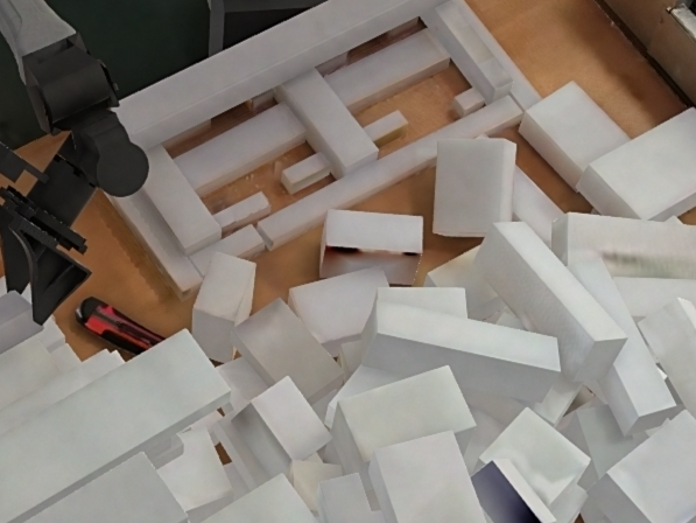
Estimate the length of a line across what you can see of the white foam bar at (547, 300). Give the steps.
Real size: about 20.4 cm
Endpoints: (487, 232), (608, 369)
Size in pixels = sqrt((608 - 487)^2 + (369 - 232)^2) = 183 px
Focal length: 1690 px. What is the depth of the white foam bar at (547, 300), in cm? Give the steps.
Distance = focal length * real size / size in pixels = 1690 * 20.4 / 183 = 188.4 cm
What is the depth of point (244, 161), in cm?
209.8
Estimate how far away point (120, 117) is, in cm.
203.5
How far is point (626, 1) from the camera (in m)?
2.220
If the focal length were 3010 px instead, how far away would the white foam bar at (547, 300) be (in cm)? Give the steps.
Distance = focal length * real size / size in pixels = 3010 * 20.4 / 183 = 335.5 cm
